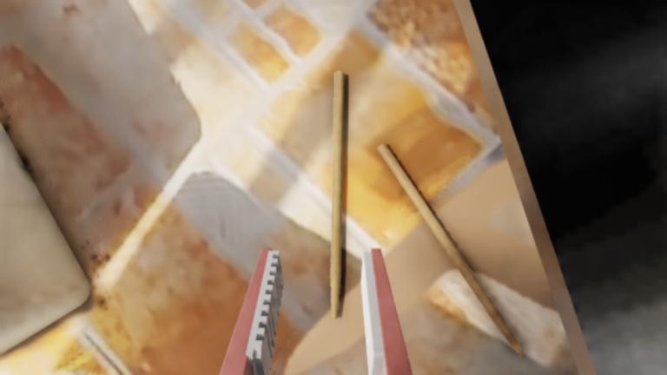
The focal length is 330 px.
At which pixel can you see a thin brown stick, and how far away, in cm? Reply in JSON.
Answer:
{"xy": [334, 209], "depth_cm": 22.4}

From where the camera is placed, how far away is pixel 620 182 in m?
0.093

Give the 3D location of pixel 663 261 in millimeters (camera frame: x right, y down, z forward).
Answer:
(91, 20, 92)

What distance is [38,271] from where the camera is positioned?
0.642 feet

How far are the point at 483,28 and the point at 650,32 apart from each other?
4.8 cm

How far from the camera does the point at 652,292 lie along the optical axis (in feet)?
0.299

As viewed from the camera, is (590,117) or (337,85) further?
(337,85)

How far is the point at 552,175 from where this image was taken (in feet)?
0.306

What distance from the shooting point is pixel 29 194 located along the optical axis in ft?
0.726

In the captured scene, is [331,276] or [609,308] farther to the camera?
[331,276]

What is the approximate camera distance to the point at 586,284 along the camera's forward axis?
0.299ft

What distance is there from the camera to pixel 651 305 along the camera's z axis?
0.091 meters

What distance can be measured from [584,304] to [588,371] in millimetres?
19

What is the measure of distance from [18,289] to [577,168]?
0.850 ft

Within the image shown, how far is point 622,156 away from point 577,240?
0.027m

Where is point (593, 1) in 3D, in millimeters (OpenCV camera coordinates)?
(75, -54, 97)

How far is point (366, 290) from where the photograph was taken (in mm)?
112

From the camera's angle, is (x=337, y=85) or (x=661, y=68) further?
(x=337, y=85)
